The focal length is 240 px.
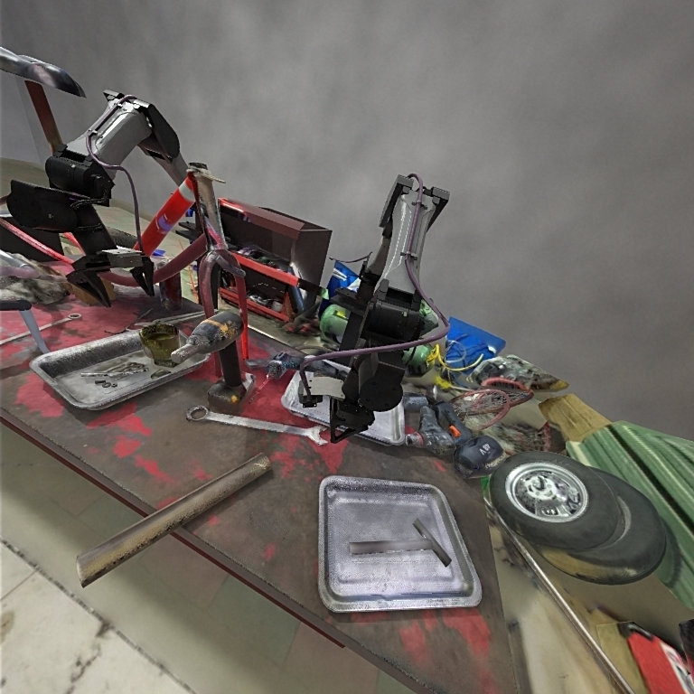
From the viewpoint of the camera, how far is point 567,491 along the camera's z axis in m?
0.913

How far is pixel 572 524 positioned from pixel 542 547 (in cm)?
13.9

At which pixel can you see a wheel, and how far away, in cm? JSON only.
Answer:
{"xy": [545, 505], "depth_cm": 90.6}

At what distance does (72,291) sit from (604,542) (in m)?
1.892

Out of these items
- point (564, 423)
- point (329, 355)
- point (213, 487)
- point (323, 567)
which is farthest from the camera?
point (564, 423)

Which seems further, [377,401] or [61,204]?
[61,204]

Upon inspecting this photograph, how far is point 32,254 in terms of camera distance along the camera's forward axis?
2.829 ft

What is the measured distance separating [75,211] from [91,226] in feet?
0.113

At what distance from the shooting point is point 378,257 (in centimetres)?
62.5

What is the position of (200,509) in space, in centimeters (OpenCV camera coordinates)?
(-24.1, 26.6, 40.0)

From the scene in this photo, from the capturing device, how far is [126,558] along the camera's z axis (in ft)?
1.101

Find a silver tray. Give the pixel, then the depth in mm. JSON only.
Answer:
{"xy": [100, 358], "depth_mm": 609}

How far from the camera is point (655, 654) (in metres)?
0.691

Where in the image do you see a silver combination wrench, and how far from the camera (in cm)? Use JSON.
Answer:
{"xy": [316, 427], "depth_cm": 61.7}

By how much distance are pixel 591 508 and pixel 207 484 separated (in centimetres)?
118.3

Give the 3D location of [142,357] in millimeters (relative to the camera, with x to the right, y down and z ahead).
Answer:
(-549, 28, 655)

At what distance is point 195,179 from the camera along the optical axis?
1.621 feet

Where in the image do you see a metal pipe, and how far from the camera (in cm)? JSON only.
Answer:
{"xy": [153, 528], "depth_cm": 36.0}

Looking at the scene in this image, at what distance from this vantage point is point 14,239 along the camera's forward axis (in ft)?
2.656

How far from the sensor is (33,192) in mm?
411

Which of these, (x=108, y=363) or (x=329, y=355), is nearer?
(x=329, y=355)
